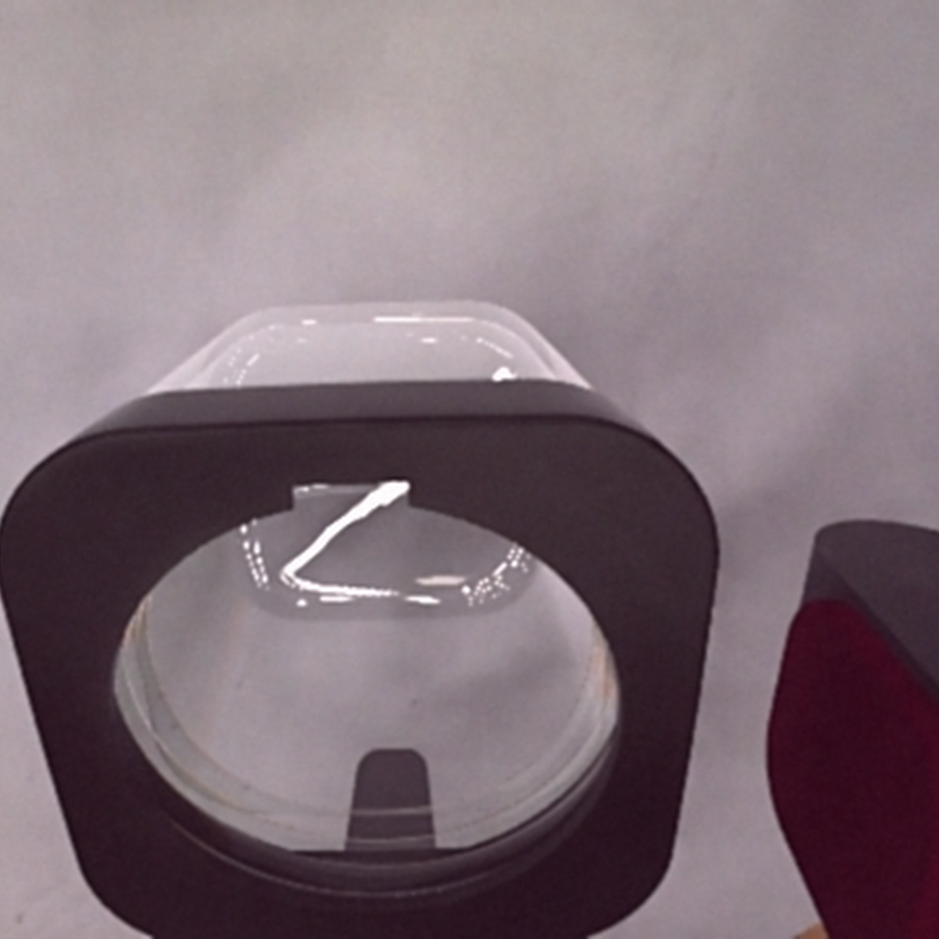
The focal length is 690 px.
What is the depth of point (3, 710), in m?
0.176
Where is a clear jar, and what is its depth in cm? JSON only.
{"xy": [402, 648], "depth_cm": 14.5}
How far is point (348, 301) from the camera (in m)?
0.138
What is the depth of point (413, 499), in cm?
6.6
